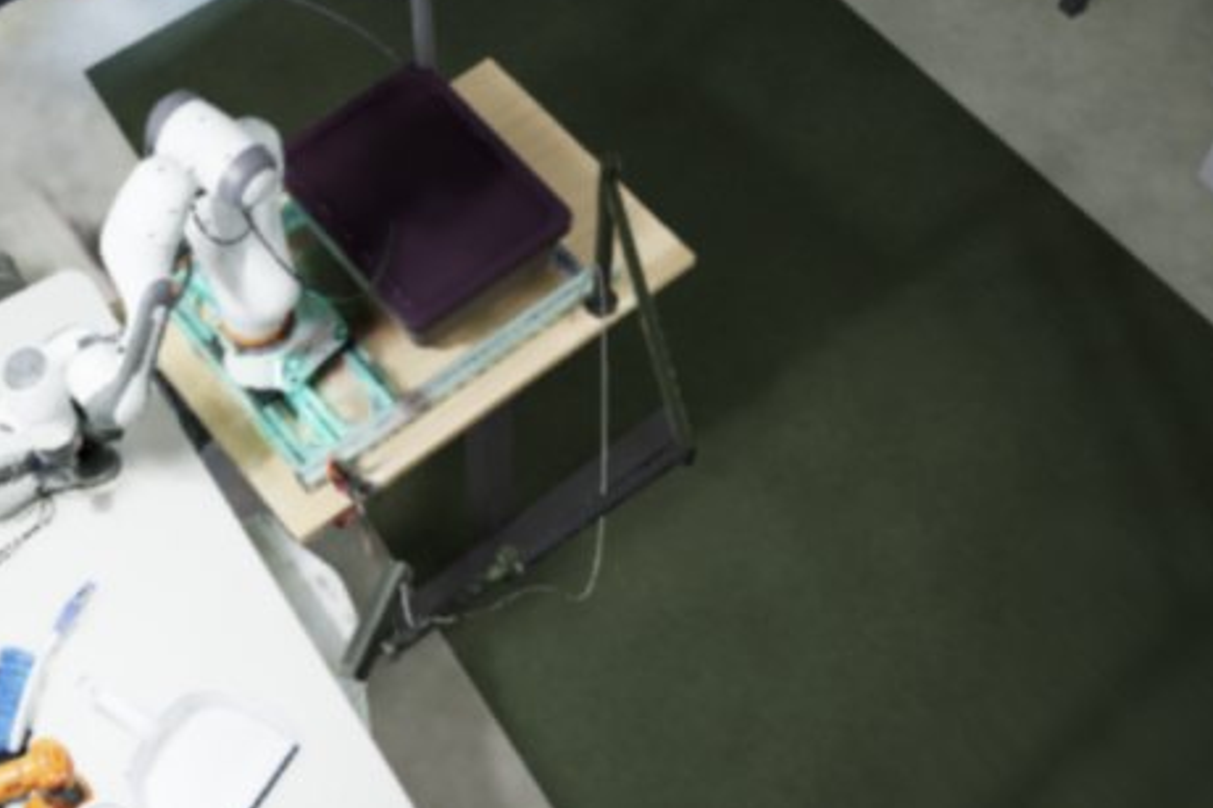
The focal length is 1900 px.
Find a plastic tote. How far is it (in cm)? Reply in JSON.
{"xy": [440, 251], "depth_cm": 337.1}
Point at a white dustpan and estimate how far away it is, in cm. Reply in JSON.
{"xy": [219, 738], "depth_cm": 293.6}
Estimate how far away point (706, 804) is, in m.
3.723
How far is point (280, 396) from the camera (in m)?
3.377
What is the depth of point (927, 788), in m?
3.727
